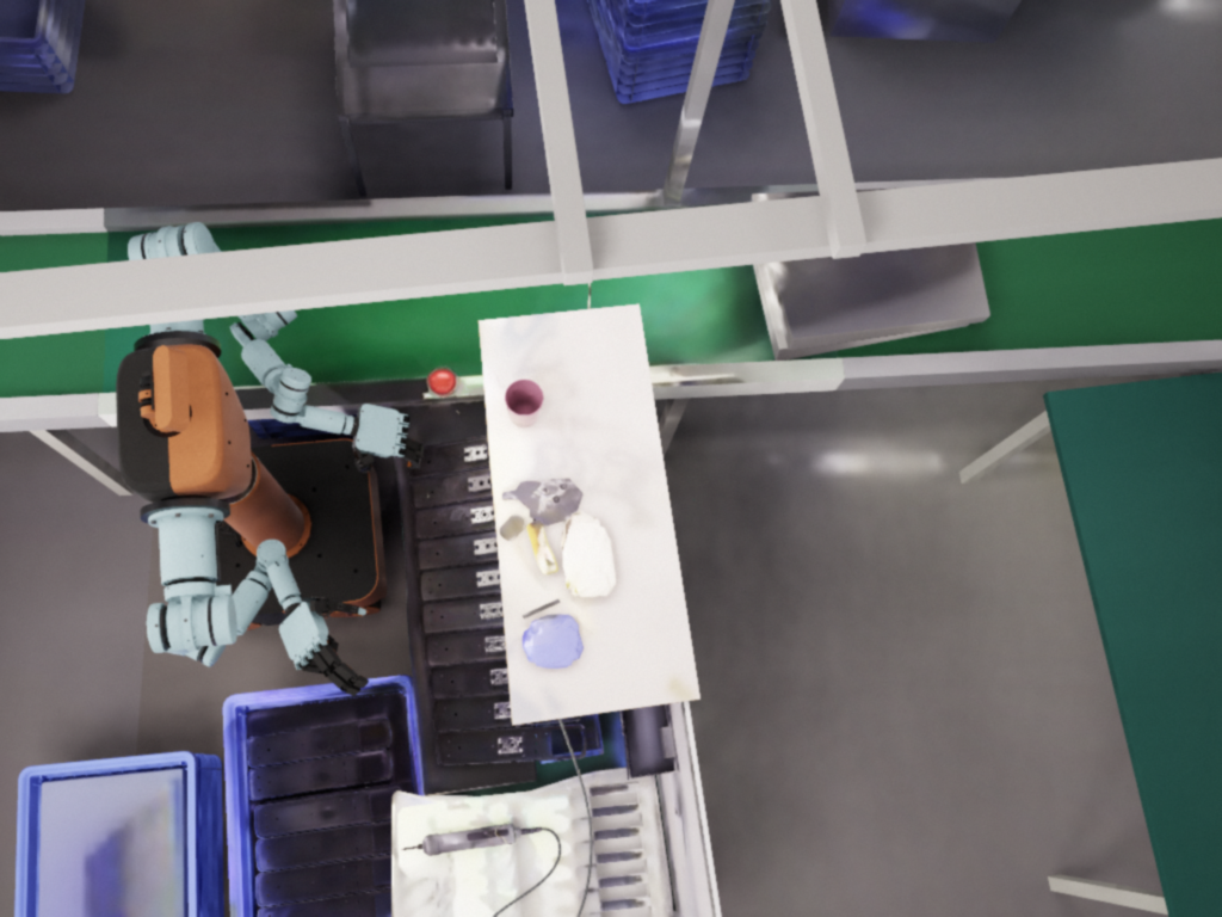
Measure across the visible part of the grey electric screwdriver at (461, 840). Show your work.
Real size ≈ 29.7 cm
Edge pixels: (402, 850), (541, 827)
Size in the image = √((541 - 402)² + (850 - 827)²) = 141 px
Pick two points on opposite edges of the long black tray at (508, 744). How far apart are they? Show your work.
Real size ≈ 26.8 cm
Edge pixels: (435, 749), (551, 742)
Size in the image = √((551 - 435)² + (749 - 742)²) = 116 px
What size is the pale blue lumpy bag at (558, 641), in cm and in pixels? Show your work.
Real size ≈ 10.9 cm
Edge pixels: (522, 641), (581, 641)
Size in the image = 581 - 522 = 59 px
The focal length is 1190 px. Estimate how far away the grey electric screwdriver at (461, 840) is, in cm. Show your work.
Distance = focal length · real size / size in the image = 1190 · 29.7 / 141 = 250.7 cm
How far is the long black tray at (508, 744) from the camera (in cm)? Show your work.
Distance = focal length · real size / size in the image = 1190 · 26.8 / 116 = 274.9 cm
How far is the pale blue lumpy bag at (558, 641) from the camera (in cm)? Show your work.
Distance = focal length · real size / size in the image = 1190 · 10.9 / 59 = 219.8 cm
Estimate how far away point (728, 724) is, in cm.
349.0
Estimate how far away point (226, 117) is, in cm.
388.5
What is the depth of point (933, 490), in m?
3.725
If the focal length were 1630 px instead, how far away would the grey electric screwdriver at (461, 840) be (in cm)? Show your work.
Distance = focal length · real size / size in the image = 1630 · 29.7 / 141 = 343.3 cm
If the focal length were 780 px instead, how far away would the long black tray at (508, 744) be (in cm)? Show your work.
Distance = focal length · real size / size in the image = 780 · 26.8 / 116 = 180.2 cm
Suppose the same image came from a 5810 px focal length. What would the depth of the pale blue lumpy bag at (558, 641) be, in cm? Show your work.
Distance = focal length · real size / size in the image = 5810 · 10.9 / 59 = 1073.4 cm
